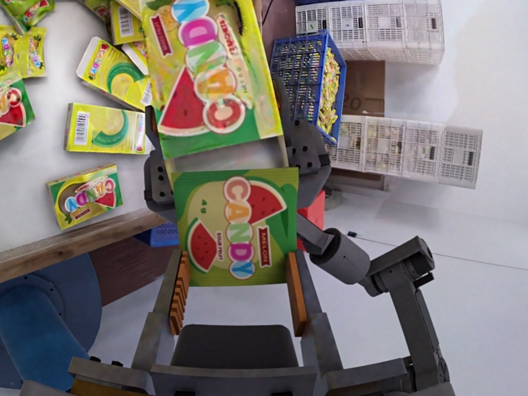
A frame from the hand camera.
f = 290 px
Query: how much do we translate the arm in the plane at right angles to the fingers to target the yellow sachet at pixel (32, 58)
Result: 22 centimetres to the left, 10 centimetres up
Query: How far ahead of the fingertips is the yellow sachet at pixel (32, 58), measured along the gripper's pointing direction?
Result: 17 centimetres
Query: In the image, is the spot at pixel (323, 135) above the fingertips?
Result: yes
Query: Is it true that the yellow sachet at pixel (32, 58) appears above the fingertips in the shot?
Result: yes
